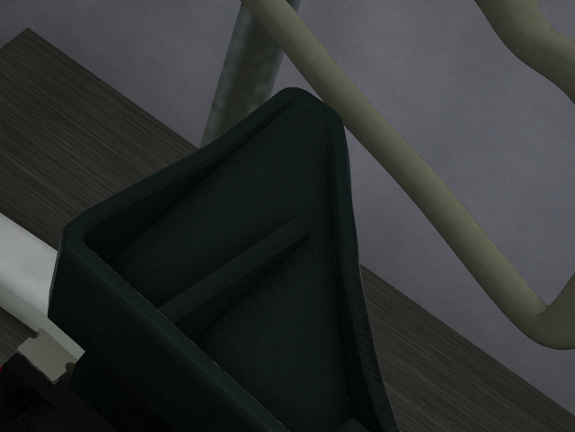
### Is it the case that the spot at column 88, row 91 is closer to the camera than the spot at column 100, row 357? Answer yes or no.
no

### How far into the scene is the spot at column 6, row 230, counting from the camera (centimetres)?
88.6 cm

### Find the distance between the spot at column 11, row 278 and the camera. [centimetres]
87.5 cm

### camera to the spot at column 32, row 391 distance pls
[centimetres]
36.1 cm

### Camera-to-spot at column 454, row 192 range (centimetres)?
88.9 cm

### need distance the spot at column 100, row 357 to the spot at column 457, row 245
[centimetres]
10.6 cm

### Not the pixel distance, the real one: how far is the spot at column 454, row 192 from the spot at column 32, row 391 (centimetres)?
54.2 cm

